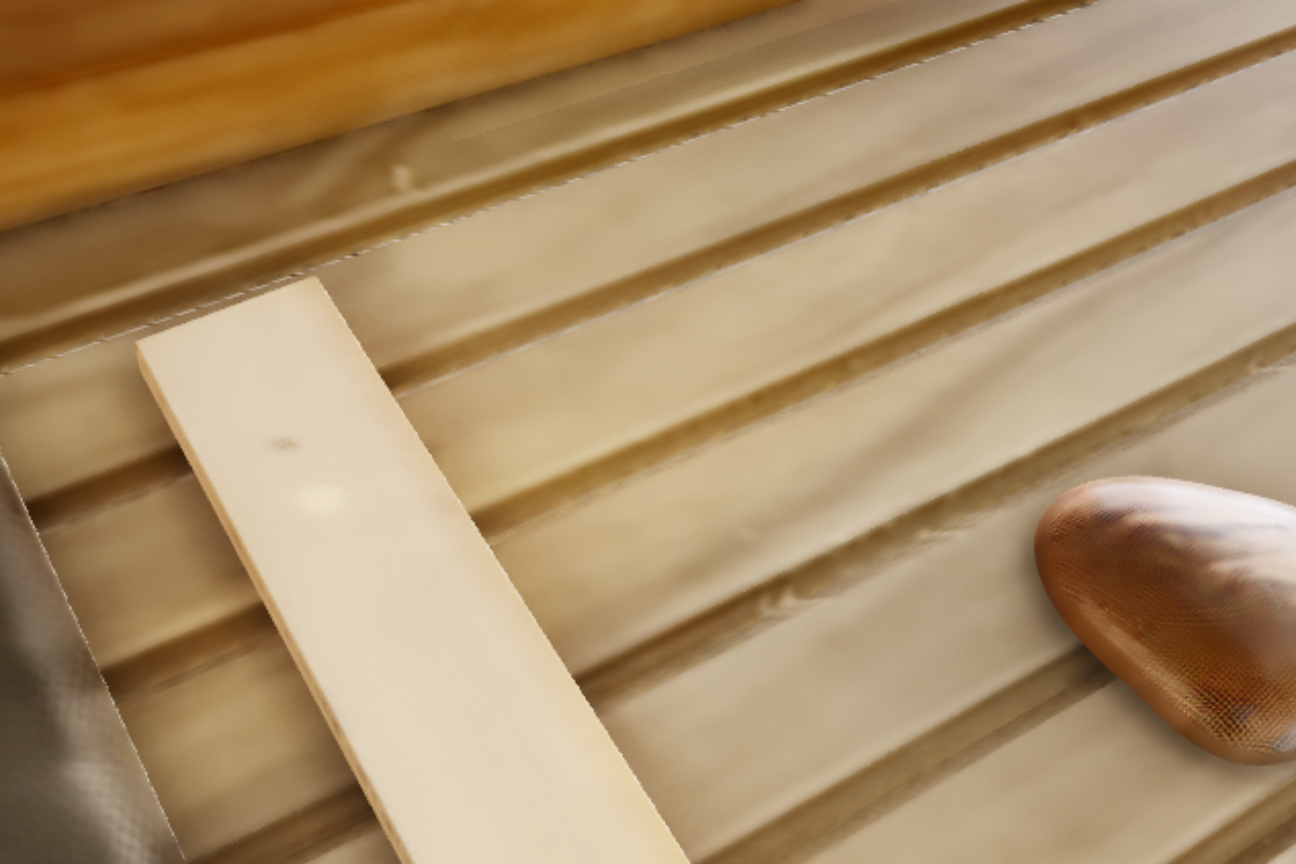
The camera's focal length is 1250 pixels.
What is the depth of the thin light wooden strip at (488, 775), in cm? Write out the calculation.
Actual size ≈ 3.1 cm
Edges: (389, 838), (591, 710)
Size in pixels = sqrt((591 - 389)^2 + (838 - 710)^2) = 239 px
Distance from the camera = focal length * actual size / size in pixels = 1250 * 3.1 / 239 = 16.2 cm
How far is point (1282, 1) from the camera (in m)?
0.270
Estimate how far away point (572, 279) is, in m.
0.210
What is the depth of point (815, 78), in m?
0.244
